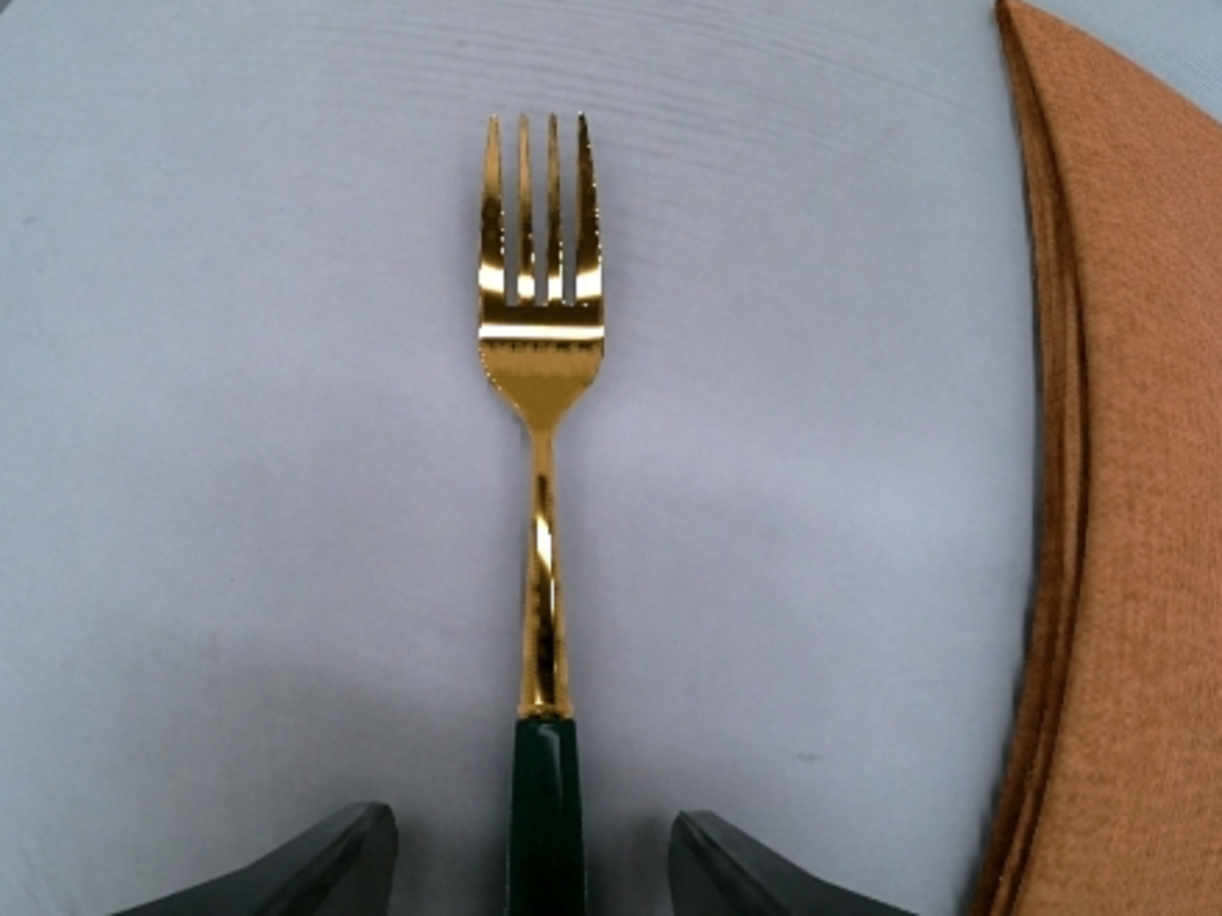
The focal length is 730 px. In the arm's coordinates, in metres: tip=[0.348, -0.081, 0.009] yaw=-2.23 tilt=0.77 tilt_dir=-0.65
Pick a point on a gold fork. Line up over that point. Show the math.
Gold fork: pixel (533, 363)
Going straight down, the gripper lands at: (535, 787)
Gap right in the image ≈ -0.001 m
Gap up in the image ≈ 0.074 m
Image right, in the arm's axes = (cos(yaw), sin(yaw)) = (cos(-2.23), sin(-2.23)) = (-0.612, -0.790)
Image up, in the arm's axes = (-sin(yaw), cos(yaw)) = (0.790, -0.612)
Move = gap right × image right + gap up × image up = -0.001 × (-0.612, -0.790) + 0.074 × (0.790, -0.612) = (0.059, -0.044) m
New position = tip + move = (0.348, -0.081) + (0.059, -0.044) = (0.407, -0.125) m
Distance to move = √(0.059² + (-0.044)²) = 0.074 m
Lined up before the move (within 0.02 m)? 0.074 ≥ 0.02, so no
